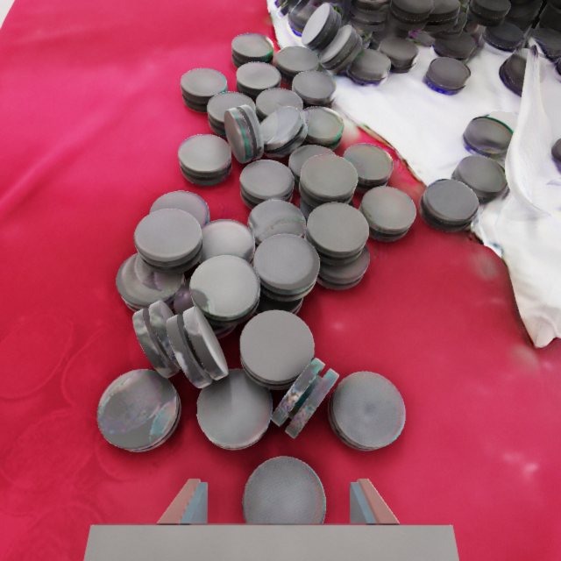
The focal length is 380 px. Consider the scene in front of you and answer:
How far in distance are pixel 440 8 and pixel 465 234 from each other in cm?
19.7

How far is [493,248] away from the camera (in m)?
0.22

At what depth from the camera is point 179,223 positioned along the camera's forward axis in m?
0.20

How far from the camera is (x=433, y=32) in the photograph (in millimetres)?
321

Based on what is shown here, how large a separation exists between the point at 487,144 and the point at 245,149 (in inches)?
6.55

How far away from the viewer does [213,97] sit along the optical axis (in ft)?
0.87

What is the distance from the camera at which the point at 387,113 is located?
28.8 cm

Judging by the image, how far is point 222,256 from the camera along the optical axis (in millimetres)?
189

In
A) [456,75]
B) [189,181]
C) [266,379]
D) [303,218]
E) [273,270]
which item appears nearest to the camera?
[266,379]

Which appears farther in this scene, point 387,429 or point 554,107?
point 554,107

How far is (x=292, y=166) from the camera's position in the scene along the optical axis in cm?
24.0

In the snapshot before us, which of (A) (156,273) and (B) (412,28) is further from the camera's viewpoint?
(B) (412,28)

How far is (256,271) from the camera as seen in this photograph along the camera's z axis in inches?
7.33

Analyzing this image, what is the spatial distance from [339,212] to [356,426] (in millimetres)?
108

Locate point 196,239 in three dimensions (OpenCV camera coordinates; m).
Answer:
(-0.042, -0.020, 0.192)

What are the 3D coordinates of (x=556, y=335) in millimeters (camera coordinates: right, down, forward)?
(130, 26, 180)

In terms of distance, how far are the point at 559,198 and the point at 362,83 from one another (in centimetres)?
16.4
